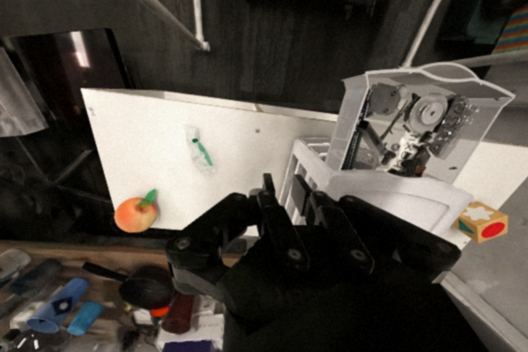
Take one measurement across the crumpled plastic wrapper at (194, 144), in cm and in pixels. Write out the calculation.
True size ≈ 10.0 cm
Endpoints: (186, 125), (208, 173)
Size in pixels = √((208 − 186)² + (173 − 125)²) = 53 px
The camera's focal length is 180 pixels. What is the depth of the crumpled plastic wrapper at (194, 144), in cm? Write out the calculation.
Depth = focal length × true size / size in pixels = 180 × 10.0 / 53 = 34.0 cm
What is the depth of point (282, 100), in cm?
108.1
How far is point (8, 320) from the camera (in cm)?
76.4
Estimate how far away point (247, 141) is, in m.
0.352
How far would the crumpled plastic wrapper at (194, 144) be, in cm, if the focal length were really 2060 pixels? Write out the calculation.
Depth = focal length × true size / size in pixels = 2060 × 10.0 / 53 = 388.7 cm
